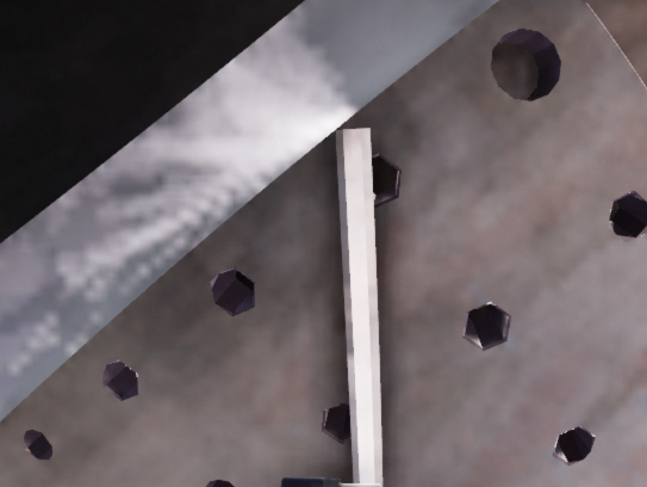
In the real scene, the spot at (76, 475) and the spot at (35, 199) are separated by 5.0 centimetres, point to point.
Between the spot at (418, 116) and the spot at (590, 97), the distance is 2.4 centimetres.
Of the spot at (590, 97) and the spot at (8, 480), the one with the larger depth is the spot at (8, 480).
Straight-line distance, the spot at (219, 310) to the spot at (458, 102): 4.4 centimetres.
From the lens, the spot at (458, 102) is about 7.1 centimetres away.
